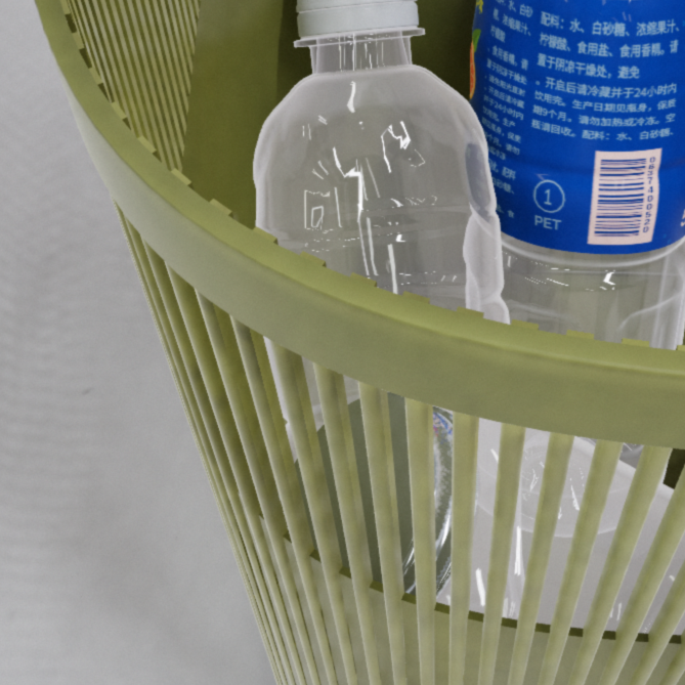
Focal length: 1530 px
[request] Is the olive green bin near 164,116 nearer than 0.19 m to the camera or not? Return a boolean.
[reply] False
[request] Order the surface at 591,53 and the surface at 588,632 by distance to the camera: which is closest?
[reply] The surface at 588,632
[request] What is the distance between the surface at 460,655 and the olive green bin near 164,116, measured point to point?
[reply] About 0.113 m
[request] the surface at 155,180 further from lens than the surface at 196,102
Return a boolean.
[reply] False
